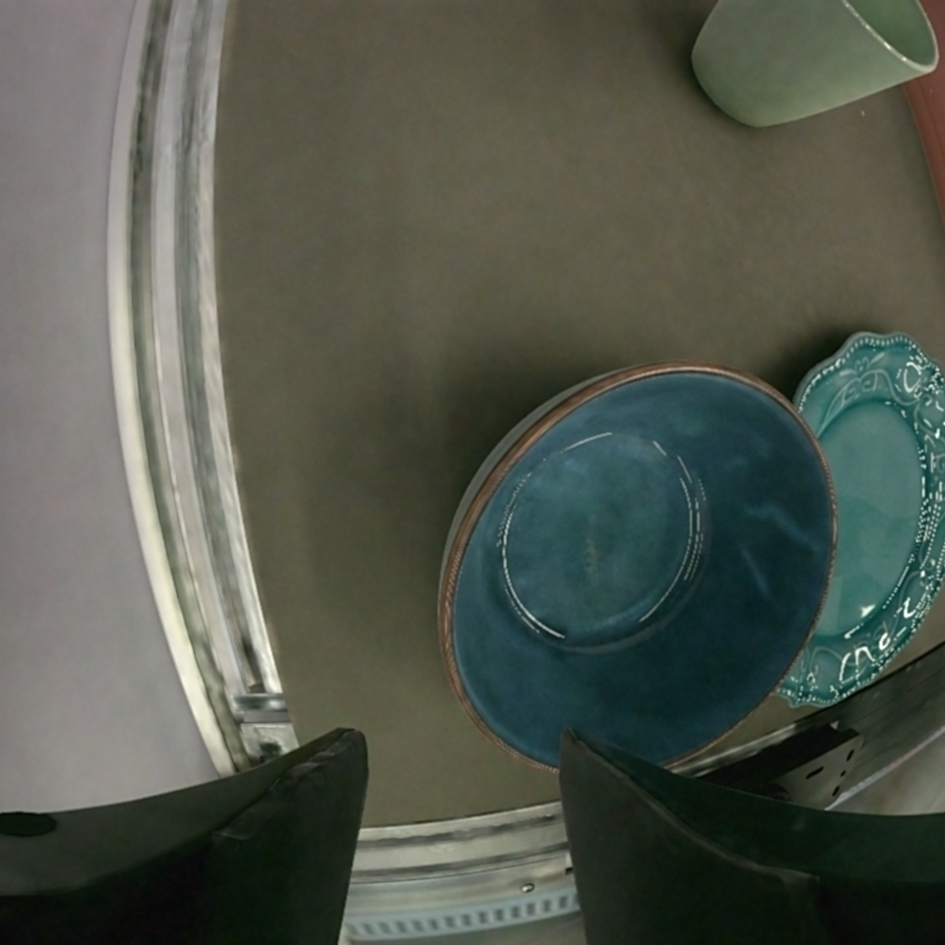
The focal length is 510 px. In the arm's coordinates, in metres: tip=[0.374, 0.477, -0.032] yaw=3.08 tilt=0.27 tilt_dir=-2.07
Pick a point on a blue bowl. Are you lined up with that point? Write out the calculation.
Blue bowl: pixel (661, 533)
Spot straight below the gripper: (441, 625)
Error right in the image ≈ 0.097 m
Error up in the image ≈ 0.002 m
Image right, in the arm's axes = (cos(yaw), sin(yaw)) = (cos(3.08), sin(3.08)) = (-0.998, 0.062)
Image up, in the arm's axes = (-sin(yaw), cos(yaw)) = (-0.062, -0.998)
Move = error right × image right + error up × image up = 0.097 × (-0.998, 0.062) + 0.002 × (-0.062, -0.998) = (-0.097, 0.004) m
New position = tip + move = (0.374, 0.477) + (-0.097, 0.004) = (0.277, 0.481) m
Length of the move = √((-0.097)² + 0.004²) = 0.097 m
Lined up (within 0.02 m)? 0.097 ≥ 0.02, so no
